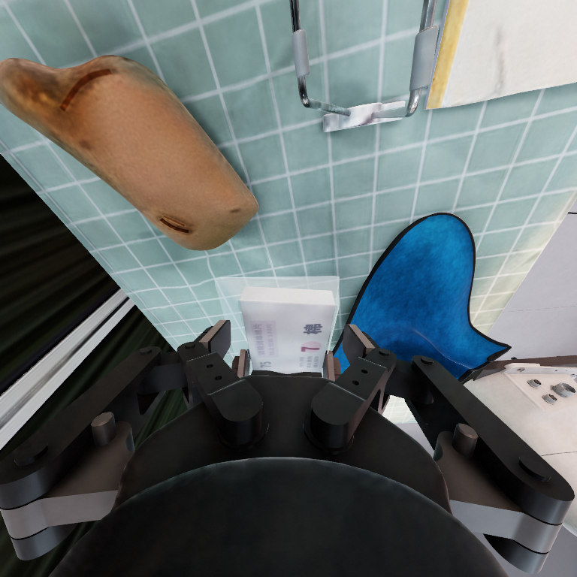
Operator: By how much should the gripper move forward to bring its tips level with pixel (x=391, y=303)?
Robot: Around 14.6 centimetres forward.
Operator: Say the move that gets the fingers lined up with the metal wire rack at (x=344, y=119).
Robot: Adjust 4.8 centimetres to the right and 16.9 centimetres up.
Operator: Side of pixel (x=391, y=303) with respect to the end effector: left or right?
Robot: Hmm, right.
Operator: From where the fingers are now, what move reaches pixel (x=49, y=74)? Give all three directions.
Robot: Approximately 15.8 centimetres to the left, 17.6 centimetres up and 1.3 centimetres forward.
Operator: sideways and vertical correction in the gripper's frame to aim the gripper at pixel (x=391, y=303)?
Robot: The alignment correction needed for pixel (x=391, y=303) in the end effector's frame is 16.1 centimetres to the right and 2.2 centimetres down.
